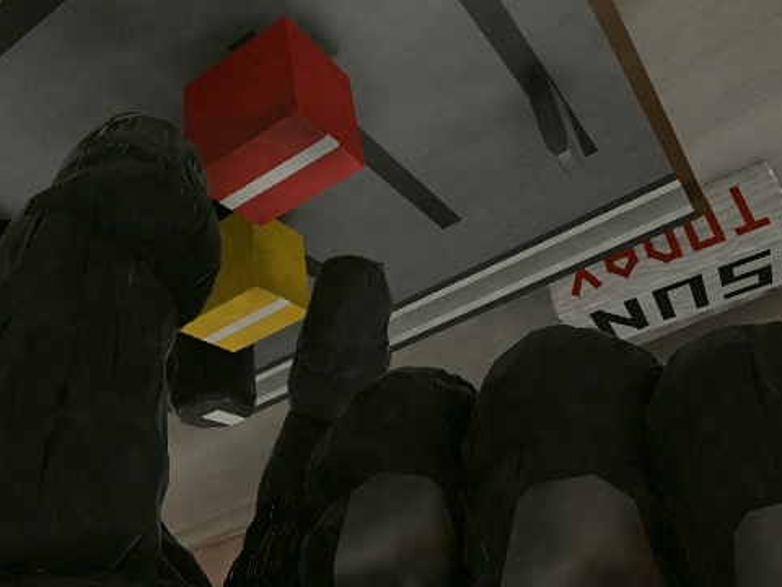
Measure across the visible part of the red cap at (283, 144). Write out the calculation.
Actual size ≈ 2.7 cm
Edge pixels: (231, 53), (313, 195)
Apparent size = √((313 − 231)² + (195 − 53)²) = 164 px
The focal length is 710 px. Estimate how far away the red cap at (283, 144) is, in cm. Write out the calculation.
Depth = focal length × actual size ÷ apparent size = 710 × 2.7 ÷ 164 = 11.7 cm
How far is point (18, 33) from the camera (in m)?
0.118
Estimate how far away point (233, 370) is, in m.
0.196
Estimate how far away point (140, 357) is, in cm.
6.3
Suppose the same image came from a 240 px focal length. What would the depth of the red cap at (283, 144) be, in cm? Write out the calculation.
Depth = focal length × actual size ÷ apparent size = 240 × 2.7 ÷ 164 = 4.0 cm
